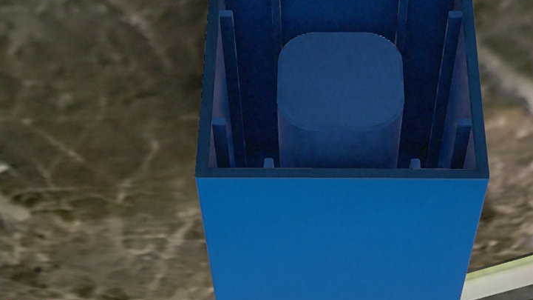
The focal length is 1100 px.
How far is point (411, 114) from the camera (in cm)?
15.9
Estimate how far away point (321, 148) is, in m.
0.128
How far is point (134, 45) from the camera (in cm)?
14.9
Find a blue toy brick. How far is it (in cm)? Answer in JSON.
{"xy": [354, 101], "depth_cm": 12.7}
